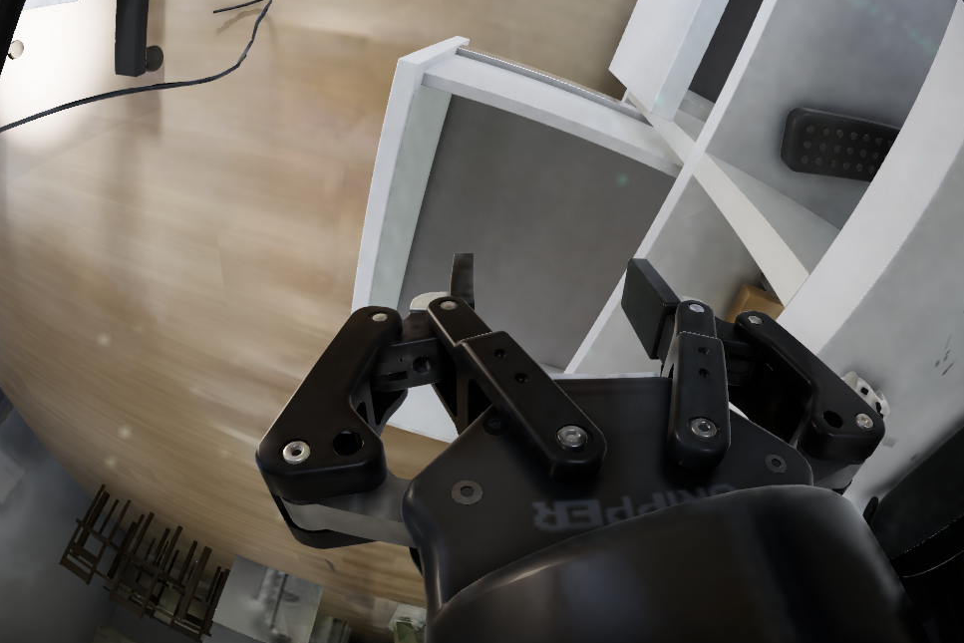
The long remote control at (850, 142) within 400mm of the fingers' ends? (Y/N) Y.
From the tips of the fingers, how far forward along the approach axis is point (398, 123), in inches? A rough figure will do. Roughly 8in.
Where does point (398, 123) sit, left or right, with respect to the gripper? Left, that's it.
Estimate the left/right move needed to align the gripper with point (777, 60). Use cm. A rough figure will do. Close to 18cm to the right.
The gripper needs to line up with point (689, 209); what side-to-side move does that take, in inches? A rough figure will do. I'd say 5in to the right.
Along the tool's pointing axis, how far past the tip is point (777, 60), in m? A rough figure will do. 0.13m in the pointing direction.
